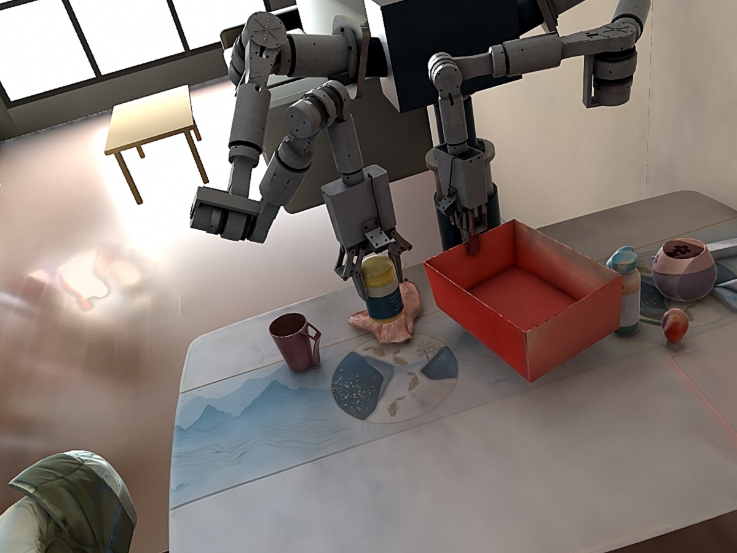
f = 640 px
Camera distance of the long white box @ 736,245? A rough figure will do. Close to 50 in.
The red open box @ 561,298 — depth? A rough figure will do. It's 47 in away.
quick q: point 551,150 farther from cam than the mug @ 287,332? Yes.
